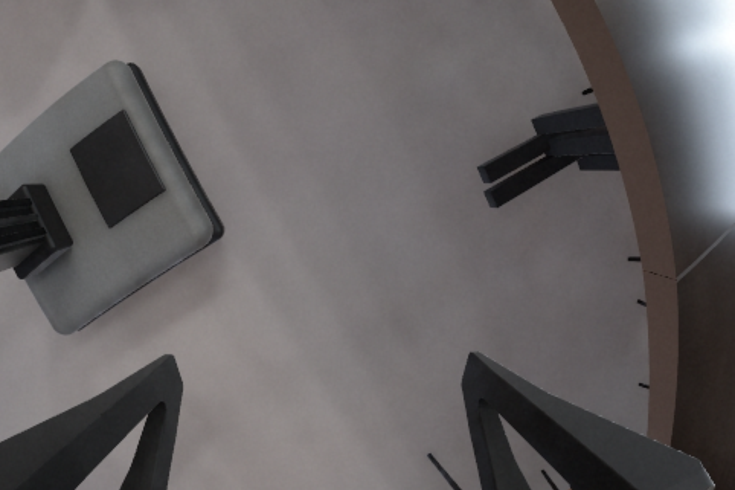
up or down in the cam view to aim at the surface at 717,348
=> down
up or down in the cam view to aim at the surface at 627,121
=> up
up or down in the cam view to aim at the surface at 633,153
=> up
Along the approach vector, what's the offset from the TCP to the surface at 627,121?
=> 15.0 cm
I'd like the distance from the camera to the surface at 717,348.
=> 27.6 cm
